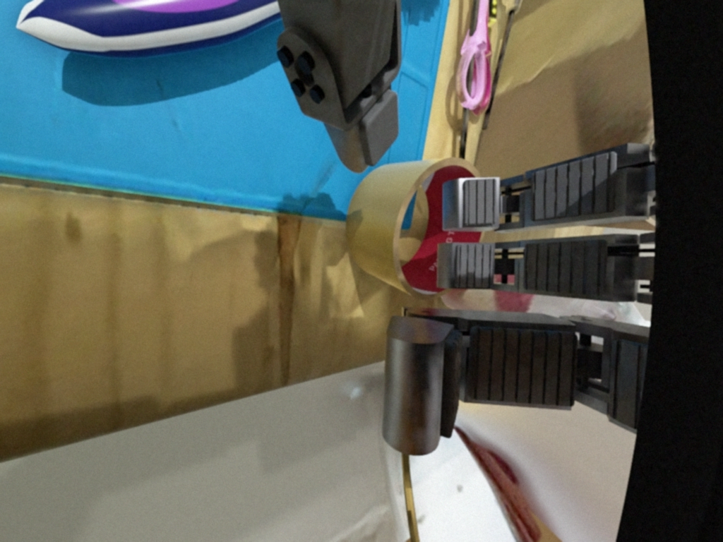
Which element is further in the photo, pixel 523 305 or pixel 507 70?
pixel 507 70

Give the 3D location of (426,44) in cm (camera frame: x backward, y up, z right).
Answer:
(-15.1, 14.7, 4.2)

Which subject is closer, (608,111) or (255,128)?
(255,128)

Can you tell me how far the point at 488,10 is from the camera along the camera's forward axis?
16.9 cm

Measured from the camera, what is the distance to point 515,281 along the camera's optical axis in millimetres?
113

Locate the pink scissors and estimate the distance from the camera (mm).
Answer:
(482,94), 174 mm

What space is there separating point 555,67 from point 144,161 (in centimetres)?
25.2

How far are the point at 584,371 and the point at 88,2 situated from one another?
0.186 m

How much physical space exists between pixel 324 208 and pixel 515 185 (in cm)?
10.1

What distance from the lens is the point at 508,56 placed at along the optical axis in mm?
188

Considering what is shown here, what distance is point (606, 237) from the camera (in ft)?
0.280

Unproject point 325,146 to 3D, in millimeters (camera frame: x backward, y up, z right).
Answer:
(-134, 71, -21)

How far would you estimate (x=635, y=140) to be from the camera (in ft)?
0.436

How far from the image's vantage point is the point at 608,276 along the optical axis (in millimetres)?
85

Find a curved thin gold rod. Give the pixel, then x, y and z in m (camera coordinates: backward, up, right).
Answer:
(410, 504), at (-0.209, -0.208, 0.044)

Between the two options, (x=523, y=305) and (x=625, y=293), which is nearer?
(x=625, y=293)

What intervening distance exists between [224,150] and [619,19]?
0.772 ft

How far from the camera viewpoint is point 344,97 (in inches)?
2.56

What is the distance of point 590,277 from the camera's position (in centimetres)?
8.7
